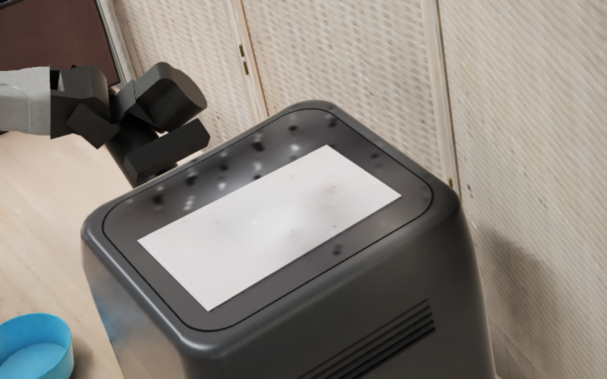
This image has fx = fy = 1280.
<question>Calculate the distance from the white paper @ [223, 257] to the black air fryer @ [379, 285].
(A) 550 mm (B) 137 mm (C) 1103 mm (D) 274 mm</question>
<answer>B</answer>
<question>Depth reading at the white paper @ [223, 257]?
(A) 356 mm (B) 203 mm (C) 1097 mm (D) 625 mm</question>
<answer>C</answer>
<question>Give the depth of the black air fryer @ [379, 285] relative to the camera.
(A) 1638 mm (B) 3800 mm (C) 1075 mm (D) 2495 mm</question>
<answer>C</answer>
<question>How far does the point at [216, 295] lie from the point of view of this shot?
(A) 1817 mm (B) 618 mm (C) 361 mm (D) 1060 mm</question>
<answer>D</answer>
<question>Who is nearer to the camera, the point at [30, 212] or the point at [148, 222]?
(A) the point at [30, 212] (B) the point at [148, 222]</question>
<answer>B</answer>
